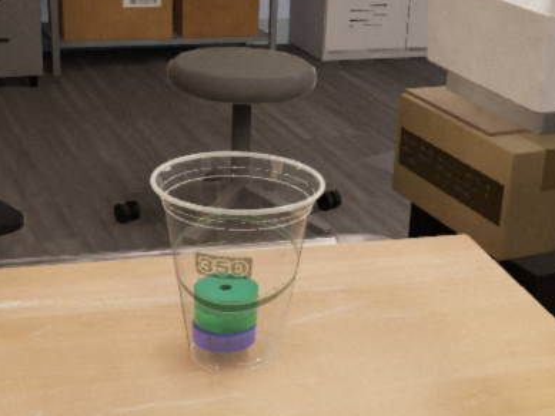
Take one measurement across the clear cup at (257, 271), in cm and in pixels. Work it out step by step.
Real size: about 12.3 cm
Edges: (230, 151), (277, 356)
Apparent size = sqrt((277 - 230)^2 + (356 - 151)^2) = 210 px
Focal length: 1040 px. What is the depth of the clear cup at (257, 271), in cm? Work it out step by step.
Depth = focal length * real size / apparent size = 1040 * 12.3 / 210 = 60.9 cm
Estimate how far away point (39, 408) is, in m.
0.540
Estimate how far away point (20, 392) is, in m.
0.552
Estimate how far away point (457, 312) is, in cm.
68.2
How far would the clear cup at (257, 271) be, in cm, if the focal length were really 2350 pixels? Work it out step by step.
Depth = focal length * real size / apparent size = 2350 * 12.3 / 210 = 137.6 cm
